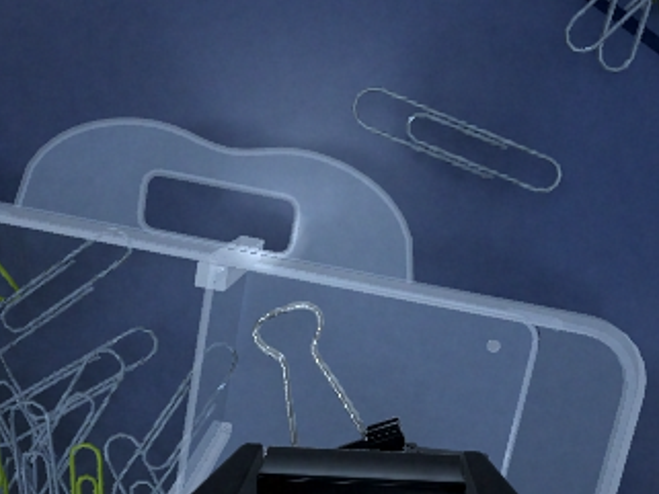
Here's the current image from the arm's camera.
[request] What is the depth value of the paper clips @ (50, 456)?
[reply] 16 centimetres
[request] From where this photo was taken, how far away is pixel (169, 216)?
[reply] 15 centimetres
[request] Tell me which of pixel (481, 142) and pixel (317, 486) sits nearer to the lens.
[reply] pixel (317, 486)
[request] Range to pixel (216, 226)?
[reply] 15 centimetres
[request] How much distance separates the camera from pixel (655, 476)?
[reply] 15 centimetres
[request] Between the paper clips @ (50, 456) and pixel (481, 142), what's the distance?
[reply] 12 centimetres
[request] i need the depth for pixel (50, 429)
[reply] 15 centimetres
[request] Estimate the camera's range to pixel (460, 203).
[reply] 15 centimetres
